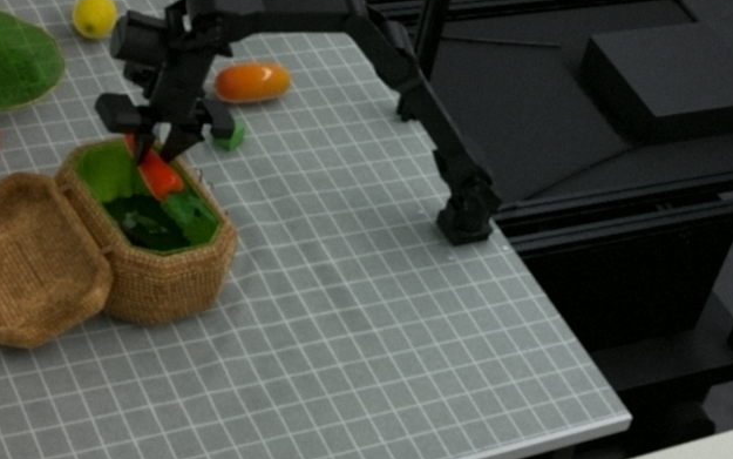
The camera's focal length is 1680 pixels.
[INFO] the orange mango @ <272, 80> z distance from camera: 2.63m.
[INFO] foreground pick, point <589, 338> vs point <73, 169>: Point <73, 169>.
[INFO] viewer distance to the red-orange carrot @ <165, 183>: 2.25m.
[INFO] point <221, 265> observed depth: 2.24m.
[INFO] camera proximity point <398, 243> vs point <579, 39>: Point <398, 243>.
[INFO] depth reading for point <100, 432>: 2.12m.
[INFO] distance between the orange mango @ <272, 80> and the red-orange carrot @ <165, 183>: 0.44m.
